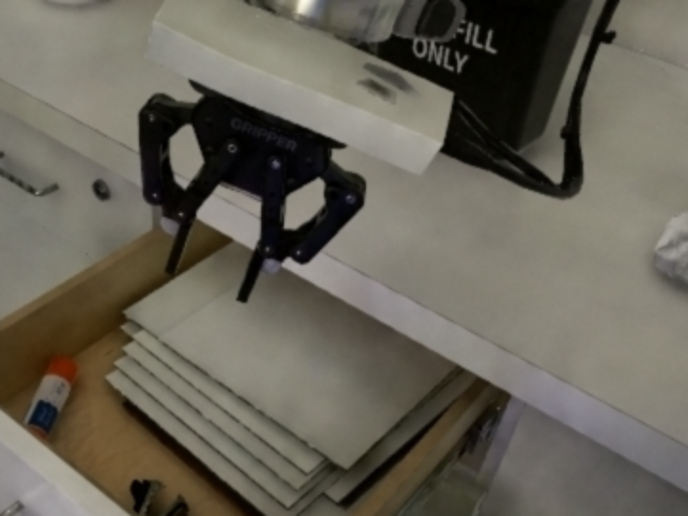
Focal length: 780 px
(1) depth of the glue stick at (39, 421)
a. 946 millimeters
b. 437 millimeters
c. 643 millimeters
Solution: c
(2) depth of the spot at (366, 317)
a. 799 millimeters
b. 436 millimeters
Solution: a
(3) depth of the spot at (292, 286)
a. 462 millimeters
b. 259 millimeters
c. 822 millimeters
d. 1465 millimeters
Solution: c
(4) depth of the spot at (115, 417)
a. 1261 millimeters
b. 207 millimeters
c. 690 millimeters
d. 377 millimeters
Solution: c
(5) depth of the spot at (437, 339)
a. 111 millimeters
b. 354 millimeters
c. 633 millimeters
d. 198 millimeters
Solution: c
(6) depth of the spot at (105, 355)
a. 1104 millimeters
b. 751 millimeters
c. 1622 millimeters
Solution: b
